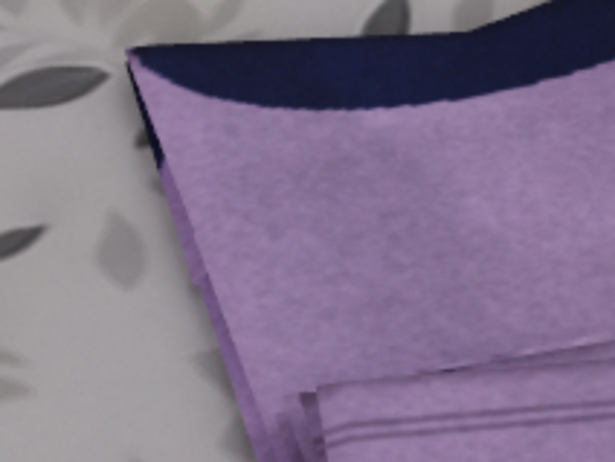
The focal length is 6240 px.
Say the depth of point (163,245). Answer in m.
1.52 m
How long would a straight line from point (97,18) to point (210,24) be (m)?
0.03 m
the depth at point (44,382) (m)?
1.49 m
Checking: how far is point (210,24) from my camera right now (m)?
1.58 m
